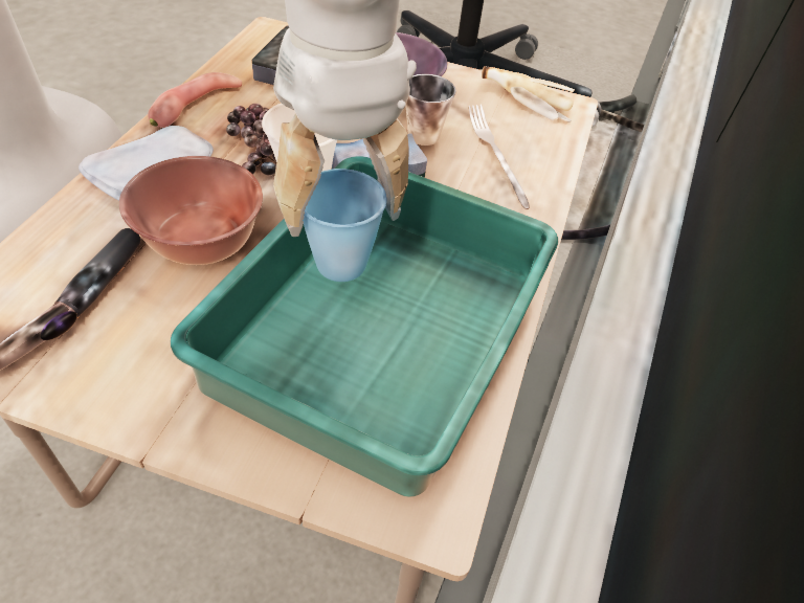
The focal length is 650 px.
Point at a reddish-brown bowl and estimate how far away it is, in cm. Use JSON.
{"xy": [168, 195], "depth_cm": 75.5}
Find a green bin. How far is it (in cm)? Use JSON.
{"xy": [364, 403], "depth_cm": 61.4}
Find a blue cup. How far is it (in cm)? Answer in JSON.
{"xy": [330, 231], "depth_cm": 54.3}
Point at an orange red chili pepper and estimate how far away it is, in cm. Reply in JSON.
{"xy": [165, 106], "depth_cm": 86.4}
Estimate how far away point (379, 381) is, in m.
0.63
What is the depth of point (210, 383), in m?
0.58
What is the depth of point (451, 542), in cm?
53.7
